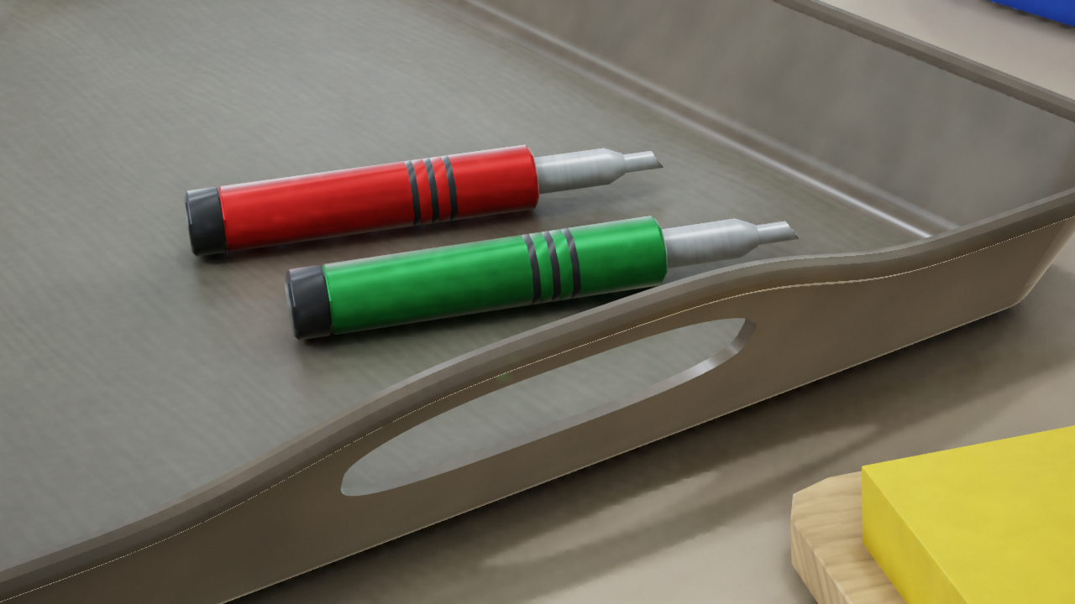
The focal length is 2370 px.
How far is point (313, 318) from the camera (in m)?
0.459
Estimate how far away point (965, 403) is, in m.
0.436
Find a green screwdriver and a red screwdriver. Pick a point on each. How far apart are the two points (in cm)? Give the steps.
Green screwdriver: at (615, 259), depth ≈ 46.7 cm
Red screwdriver: at (470, 173), depth ≈ 50.6 cm
Offset in the image plane ≈ 3.5 cm
Depth offset = 50.6 - 46.7 = 3.9 cm
Distance = √(offset in the image plane² + depth offset²) = √(3.5² + 3.9²) = 5.2 cm
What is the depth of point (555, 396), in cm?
43.9
